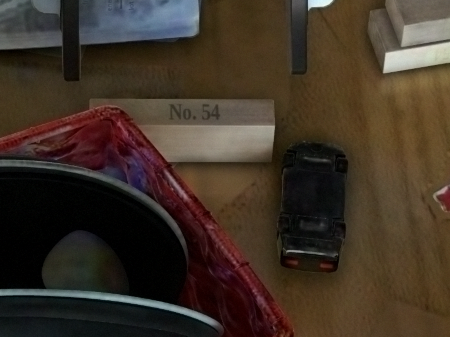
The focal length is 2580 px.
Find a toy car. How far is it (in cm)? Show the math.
Pixel: (304, 233)
Opposite edges: (281, 204), (344, 209)
Span in the image = √((344 − 281)² + (209 − 204)²) = 63 px
Real span ≈ 2.6 cm
Depth = focal length × real span / span in the image = 2580 × 2.6 / 63 = 106.5 cm
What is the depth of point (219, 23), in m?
1.122
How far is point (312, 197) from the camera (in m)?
1.042
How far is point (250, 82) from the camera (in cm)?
110.2
